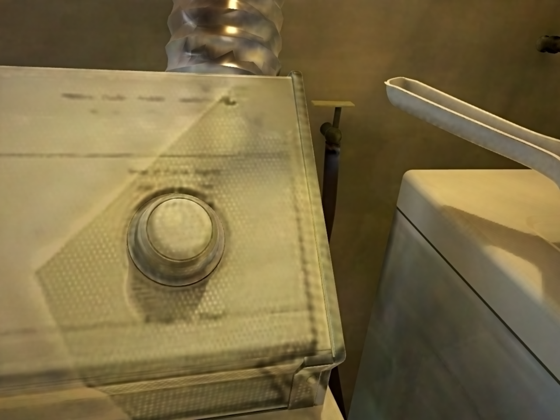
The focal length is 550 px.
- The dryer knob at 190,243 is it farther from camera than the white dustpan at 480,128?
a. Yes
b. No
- b
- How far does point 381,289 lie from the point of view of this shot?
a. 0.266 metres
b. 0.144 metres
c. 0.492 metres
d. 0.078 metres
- c
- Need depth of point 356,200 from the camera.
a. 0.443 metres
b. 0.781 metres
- b
